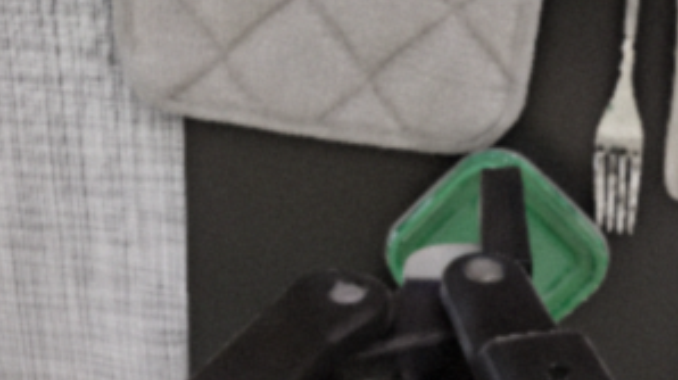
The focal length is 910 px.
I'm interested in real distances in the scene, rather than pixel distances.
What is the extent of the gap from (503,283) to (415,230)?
12.57 inches

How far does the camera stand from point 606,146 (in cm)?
43.1

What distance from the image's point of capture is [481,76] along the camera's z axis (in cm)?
42.9

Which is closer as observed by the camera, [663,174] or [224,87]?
[663,174]

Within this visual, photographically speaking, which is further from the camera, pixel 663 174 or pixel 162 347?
pixel 162 347

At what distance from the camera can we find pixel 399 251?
17.45 inches

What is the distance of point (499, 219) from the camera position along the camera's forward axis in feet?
0.472

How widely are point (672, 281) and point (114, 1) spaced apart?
0.312 meters

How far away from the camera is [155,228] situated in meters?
0.509

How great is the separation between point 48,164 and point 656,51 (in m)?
0.324

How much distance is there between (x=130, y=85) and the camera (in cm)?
48.3

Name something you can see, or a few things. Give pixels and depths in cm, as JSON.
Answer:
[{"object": "silver fork", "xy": [619, 117], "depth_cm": 42.5}]

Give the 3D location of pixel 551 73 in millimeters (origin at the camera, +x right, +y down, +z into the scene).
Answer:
(103, -56, 429)

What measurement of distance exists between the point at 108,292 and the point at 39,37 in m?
0.145

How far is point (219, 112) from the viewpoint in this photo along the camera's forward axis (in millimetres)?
468

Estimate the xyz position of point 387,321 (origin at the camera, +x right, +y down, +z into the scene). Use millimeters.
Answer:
(6, 17, 118)

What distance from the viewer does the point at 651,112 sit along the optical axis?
423 millimetres
